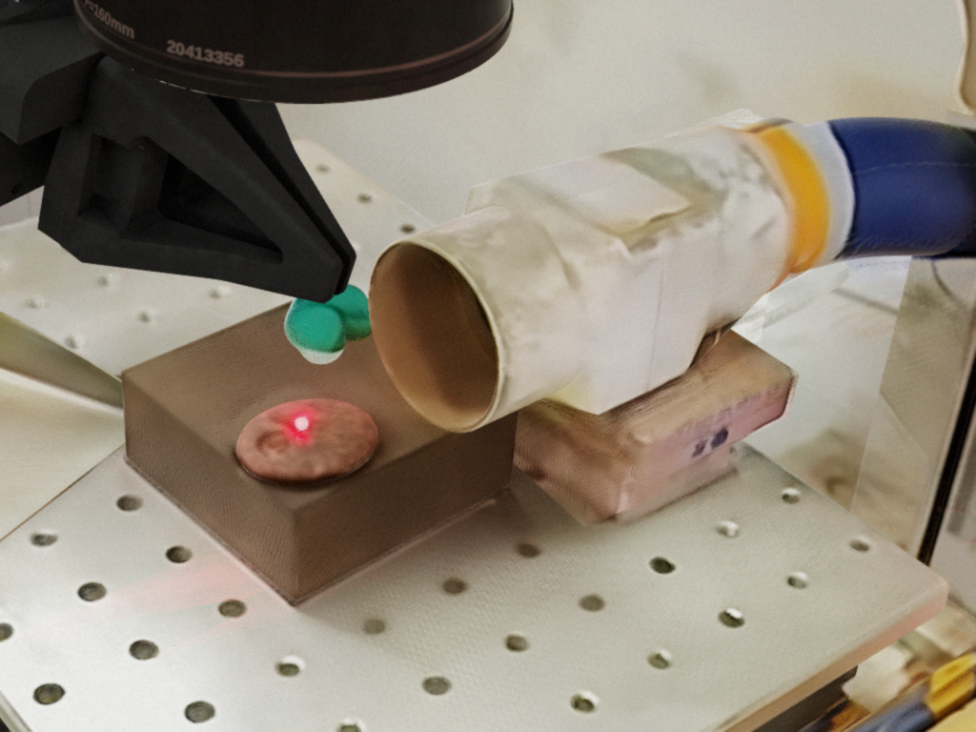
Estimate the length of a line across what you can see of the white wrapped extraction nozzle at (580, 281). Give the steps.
Real span ≈ 13.3 cm
Opposite edges: (380, 355), (826, 191)
Span in pixels = √((826 − 380)² + (355 − 191)²) = 475 px
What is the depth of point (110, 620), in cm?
42.3
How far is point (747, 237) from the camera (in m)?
0.454
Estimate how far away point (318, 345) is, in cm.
46.0
